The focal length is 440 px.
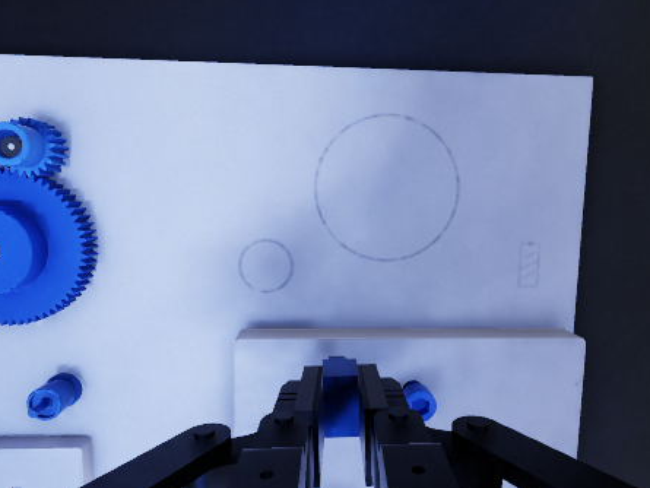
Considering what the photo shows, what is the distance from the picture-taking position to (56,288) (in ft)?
0.59

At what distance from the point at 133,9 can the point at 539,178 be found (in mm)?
186

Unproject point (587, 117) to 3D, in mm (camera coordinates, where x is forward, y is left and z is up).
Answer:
(187, -115, 55)

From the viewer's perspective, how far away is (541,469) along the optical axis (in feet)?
0.27

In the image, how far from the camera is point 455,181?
18.8 cm

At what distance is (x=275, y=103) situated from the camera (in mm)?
183

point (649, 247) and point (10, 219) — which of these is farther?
point (649, 247)

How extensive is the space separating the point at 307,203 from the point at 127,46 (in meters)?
0.10

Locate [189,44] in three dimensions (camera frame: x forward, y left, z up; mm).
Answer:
(187, 56, 83)

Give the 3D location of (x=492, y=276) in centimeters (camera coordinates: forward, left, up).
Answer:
(19.2, -7.6, -1.5)

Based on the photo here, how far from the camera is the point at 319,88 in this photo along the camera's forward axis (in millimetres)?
183

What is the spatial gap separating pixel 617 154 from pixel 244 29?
0.573ft

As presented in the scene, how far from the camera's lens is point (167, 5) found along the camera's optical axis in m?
0.18

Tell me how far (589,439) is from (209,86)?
0.24m

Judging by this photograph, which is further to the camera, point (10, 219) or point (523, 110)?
point (523, 110)

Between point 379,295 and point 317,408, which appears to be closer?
point 317,408

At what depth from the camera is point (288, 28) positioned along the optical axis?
187 millimetres

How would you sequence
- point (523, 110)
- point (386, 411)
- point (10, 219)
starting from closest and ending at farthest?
point (386, 411) < point (10, 219) < point (523, 110)

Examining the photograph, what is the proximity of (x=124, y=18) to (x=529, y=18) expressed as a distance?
17.2cm

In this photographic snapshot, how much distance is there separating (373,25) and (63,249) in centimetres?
15.7

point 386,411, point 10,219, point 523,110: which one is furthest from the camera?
point 523,110

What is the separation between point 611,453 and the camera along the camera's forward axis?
0.21 m

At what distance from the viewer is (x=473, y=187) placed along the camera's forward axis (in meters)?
0.19
